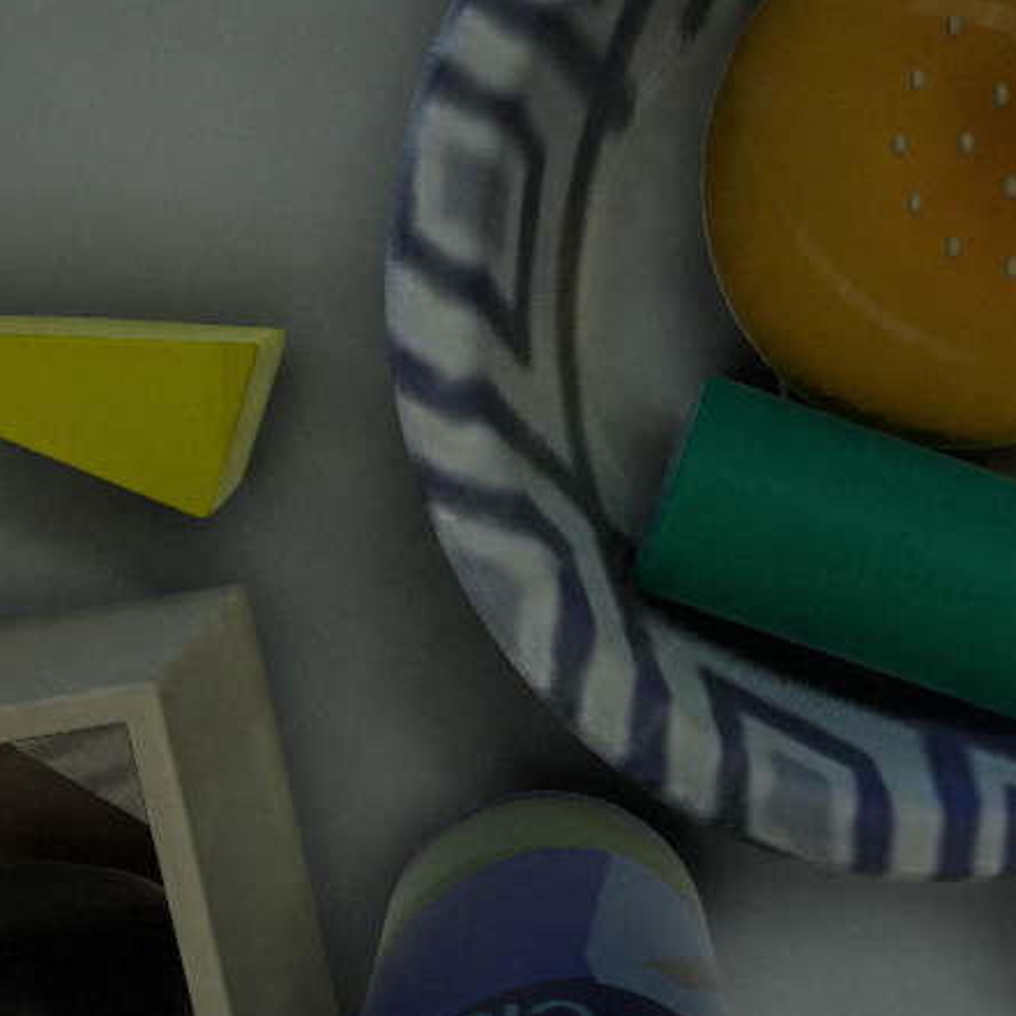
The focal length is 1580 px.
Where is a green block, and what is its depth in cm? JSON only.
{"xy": [888, 602], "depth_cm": 20.2}
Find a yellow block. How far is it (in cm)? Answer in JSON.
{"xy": [169, 411], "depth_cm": 20.3}
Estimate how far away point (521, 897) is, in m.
0.197
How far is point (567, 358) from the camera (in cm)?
21.9
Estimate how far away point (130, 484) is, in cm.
20.5
